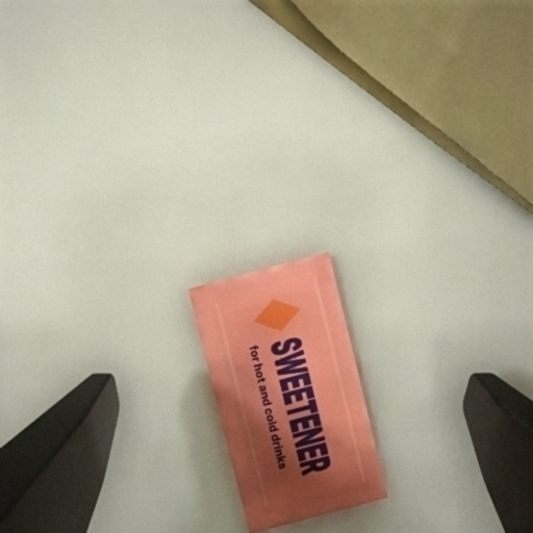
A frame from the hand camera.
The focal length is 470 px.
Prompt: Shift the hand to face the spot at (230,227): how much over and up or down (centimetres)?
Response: Translate 1.5 centimeters left and 2.2 centimeters up.

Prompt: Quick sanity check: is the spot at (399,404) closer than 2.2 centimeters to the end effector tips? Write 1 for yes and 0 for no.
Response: 0

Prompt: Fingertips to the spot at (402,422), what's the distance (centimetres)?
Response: About 3.7 centimeters straight-line.

